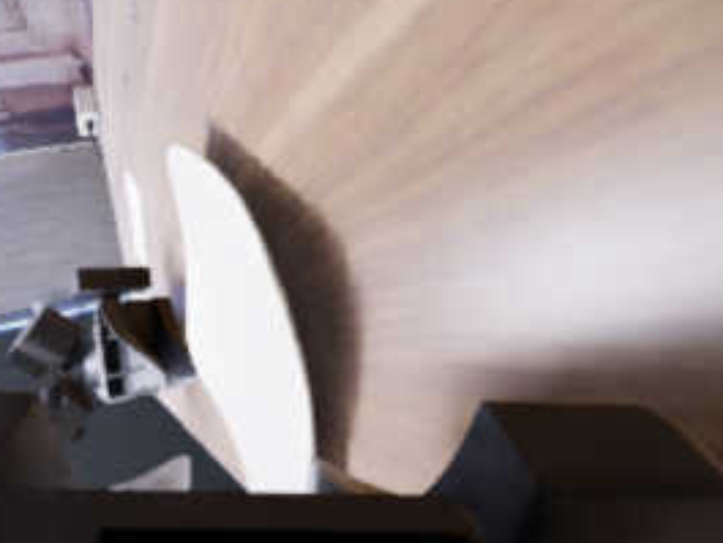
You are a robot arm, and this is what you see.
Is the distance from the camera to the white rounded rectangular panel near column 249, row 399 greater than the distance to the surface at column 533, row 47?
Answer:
Yes.
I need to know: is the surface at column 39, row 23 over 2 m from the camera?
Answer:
No.
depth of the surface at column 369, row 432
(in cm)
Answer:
20.1 cm.
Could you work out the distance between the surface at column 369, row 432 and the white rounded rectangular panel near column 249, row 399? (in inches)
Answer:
6.1 in.
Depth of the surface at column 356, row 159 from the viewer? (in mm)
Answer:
165 mm.
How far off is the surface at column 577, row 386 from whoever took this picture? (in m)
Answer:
0.117 m.
